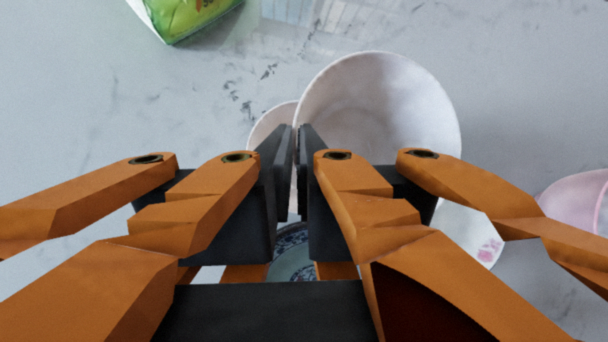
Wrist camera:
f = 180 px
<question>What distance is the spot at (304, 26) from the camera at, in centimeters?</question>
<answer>~24.5 cm</answer>
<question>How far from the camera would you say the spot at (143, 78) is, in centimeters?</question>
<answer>~21.2 cm</answer>
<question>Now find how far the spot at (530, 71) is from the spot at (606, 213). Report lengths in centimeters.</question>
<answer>~26.1 cm</answer>
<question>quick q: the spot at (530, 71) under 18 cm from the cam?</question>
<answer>no</answer>
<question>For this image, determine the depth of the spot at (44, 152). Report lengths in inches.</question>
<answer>~7.7 in</answer>
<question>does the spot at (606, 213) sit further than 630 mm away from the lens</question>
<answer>no</answer>
